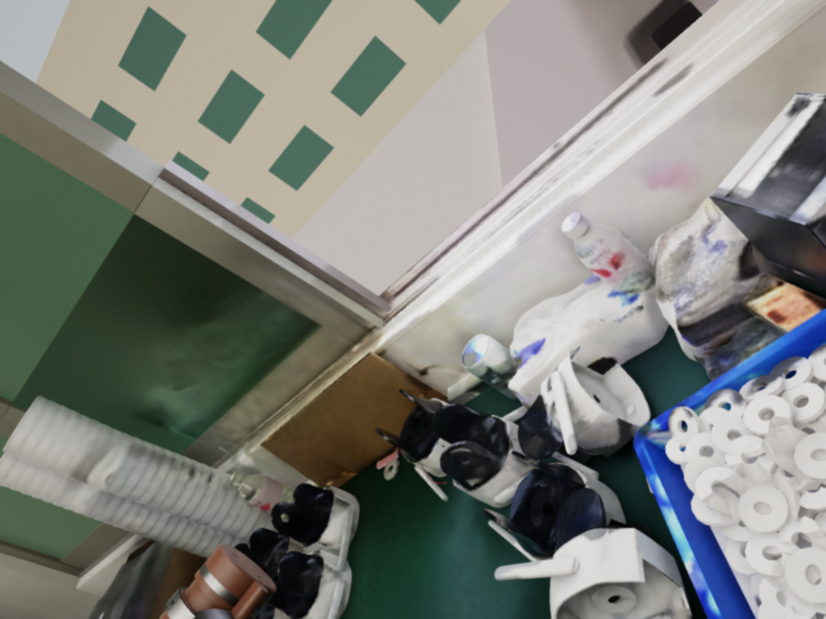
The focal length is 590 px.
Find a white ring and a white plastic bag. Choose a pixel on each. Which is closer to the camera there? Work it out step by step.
White ring: pixel (776, 500), depth ~ 52.0 cm
White plastic bag: pixel (705, 247), depth ~ 70.4 cm
Depths: 52.0 < 70.4
Answer: white ring
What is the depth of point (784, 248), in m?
0.601
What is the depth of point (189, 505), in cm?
119.4
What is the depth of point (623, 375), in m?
0.766
